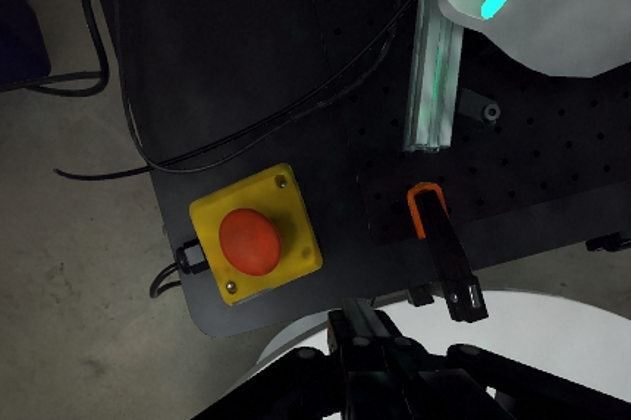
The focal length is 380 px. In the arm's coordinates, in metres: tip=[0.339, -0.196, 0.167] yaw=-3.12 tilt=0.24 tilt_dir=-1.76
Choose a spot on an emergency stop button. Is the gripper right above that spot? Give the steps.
Emergency stop button: at (251, 257)
Where the gripper would land: (305, 280)
Error right in the image ≈ -0.042 m
Error up in the image ≈ 0.026 m
Image right, in the arm's axes = (cos(yaw), sin(yaw)) = (cos(-3.12), sin(-3.12)) = (-1.000, -0.022)
Image up, in the arm's axes = (-sin(yaw), cos(yaw)) = (0.022, -1.000)
Move = error right × image right + error up × image up = -0.042 × (-1.000, -0.022) + 0.026 × (0.022, -1.000) = (0.043, -0.025) m
Target = tip + move = (0.339, -0.196) + (0.043, -0.025) = (0.382, -0.221) m
Distance to move = √(0.043² + (-0.025)²) = 0.050 m
Lined up (within 0.02 m)? 0.050 ≥ 0.02, so no
